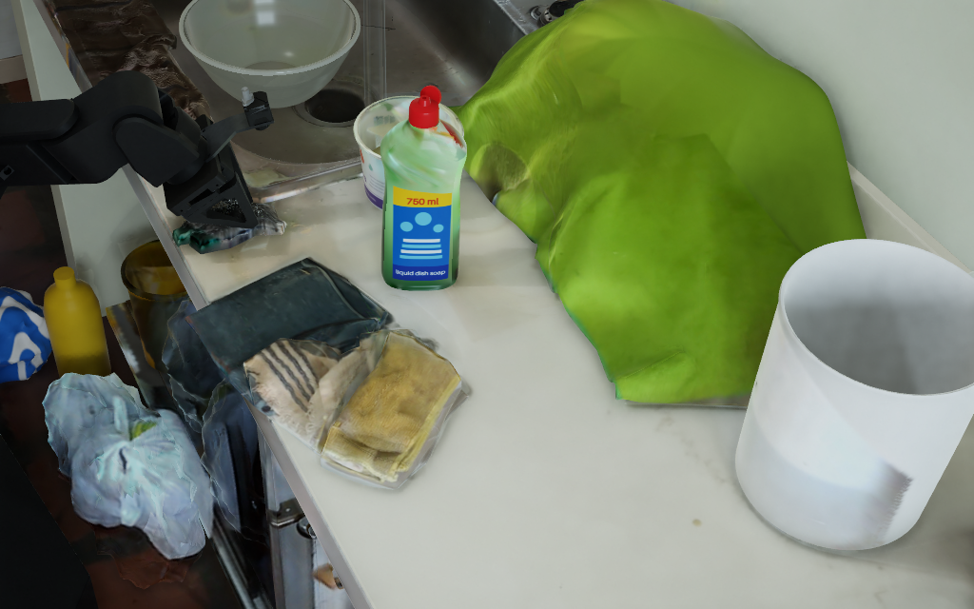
width of the white plastic bag @ 132,465 in scene (meters): 0.20
width of the yellow cloth @ 396,445 in scene (meters): 0.08
nearer item, the green dish soap bottle @ 412,215 vs the large white jug: large white jug
